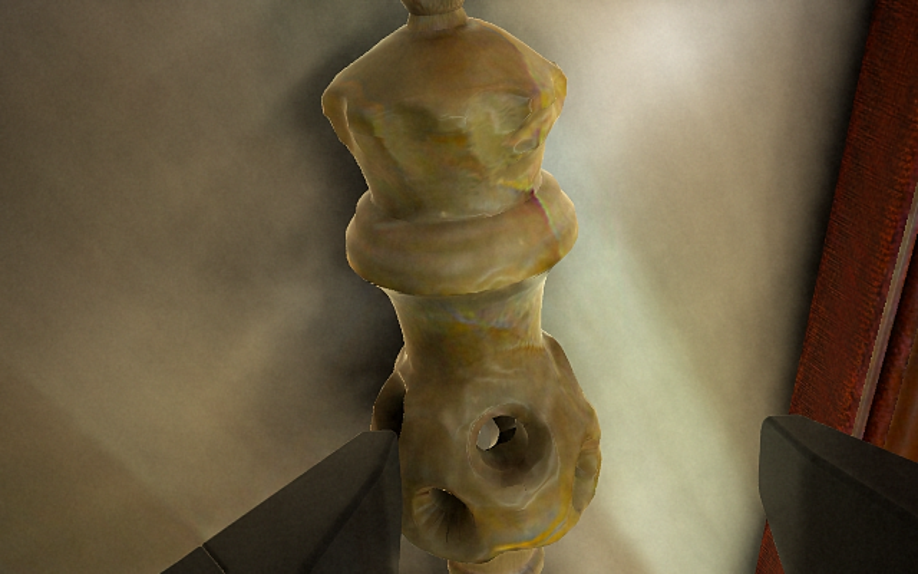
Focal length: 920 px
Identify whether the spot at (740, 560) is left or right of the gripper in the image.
Going by the photo, right.
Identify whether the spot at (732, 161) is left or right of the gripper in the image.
Going by the photo, right.
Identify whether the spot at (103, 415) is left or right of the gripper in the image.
Going by the photo, left.
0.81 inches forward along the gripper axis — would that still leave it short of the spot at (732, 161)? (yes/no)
yes
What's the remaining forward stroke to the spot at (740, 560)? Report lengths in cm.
Something like 5.8 centimetres.
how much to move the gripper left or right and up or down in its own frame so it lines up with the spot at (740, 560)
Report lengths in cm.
You'd move 4.0 centimetres to the right and 5.3 centimetres down.
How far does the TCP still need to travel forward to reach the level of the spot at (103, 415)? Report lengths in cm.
1.6 centimetres from the fingertips.
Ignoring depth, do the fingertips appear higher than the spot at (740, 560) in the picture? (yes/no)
Yes.
